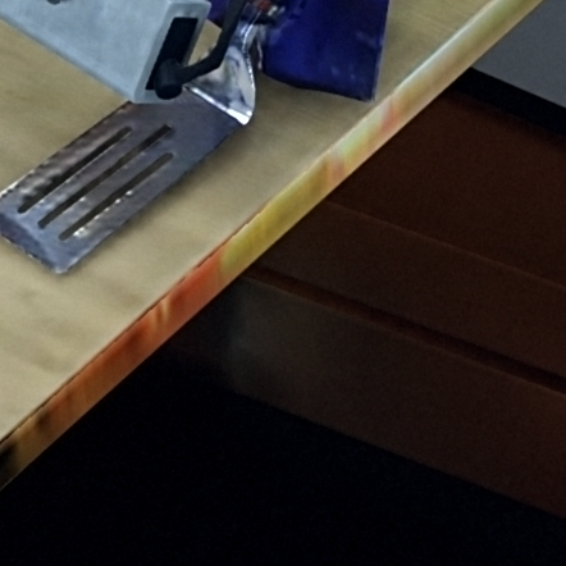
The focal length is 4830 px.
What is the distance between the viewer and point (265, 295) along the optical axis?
9.320 feet

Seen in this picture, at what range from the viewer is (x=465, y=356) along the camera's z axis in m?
2.779

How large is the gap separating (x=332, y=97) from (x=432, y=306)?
1.149 meters

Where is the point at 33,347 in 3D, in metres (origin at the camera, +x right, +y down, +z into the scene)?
(-0.080, 0.021, 1.549)

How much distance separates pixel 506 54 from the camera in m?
2.756

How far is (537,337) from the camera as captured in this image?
8.993ft

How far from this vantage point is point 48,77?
1648mm

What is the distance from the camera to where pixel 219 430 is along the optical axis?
9.488 ft

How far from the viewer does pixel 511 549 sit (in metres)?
2.803

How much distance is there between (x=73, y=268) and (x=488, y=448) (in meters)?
1.258

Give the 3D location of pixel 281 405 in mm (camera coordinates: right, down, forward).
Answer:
(-1, 73, 2897)

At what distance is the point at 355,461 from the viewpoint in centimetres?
286.5

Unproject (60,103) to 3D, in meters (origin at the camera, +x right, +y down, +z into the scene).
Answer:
(-0.075, -0.061, 1.638)

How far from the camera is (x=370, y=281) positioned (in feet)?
9.155
